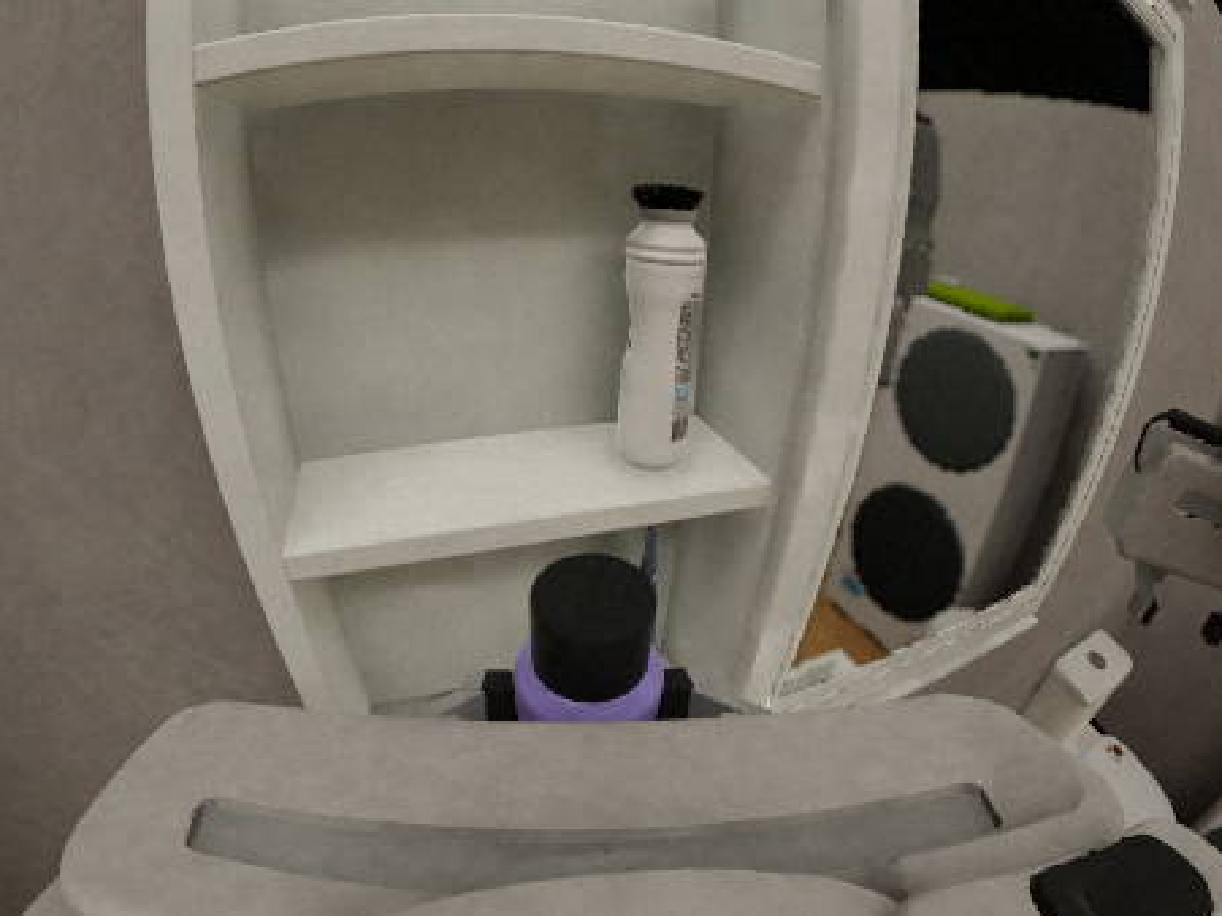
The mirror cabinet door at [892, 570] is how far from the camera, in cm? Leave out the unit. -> 37.3
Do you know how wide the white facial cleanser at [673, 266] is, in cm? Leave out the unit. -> 3.1
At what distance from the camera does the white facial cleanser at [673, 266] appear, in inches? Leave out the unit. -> 9.8
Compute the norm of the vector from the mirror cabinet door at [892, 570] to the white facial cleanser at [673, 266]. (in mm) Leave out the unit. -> 271
